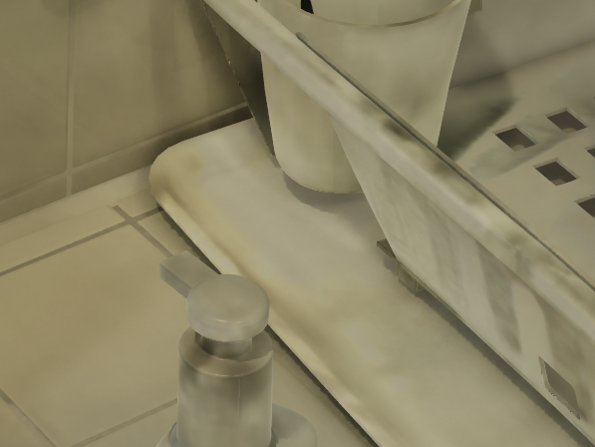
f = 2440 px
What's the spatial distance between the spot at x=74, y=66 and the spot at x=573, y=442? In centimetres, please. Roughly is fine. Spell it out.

Twenty-eight centimetres.

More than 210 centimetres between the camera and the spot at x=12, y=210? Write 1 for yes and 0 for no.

0

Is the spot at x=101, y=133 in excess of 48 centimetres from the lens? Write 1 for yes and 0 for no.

1

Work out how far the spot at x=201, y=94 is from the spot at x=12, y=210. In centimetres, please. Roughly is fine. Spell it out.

Eleven centimetres.

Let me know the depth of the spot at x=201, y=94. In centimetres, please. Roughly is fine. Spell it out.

One hundred fourteen centimetres.

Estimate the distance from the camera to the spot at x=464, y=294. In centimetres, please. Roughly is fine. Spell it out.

One hundred one centimetres.

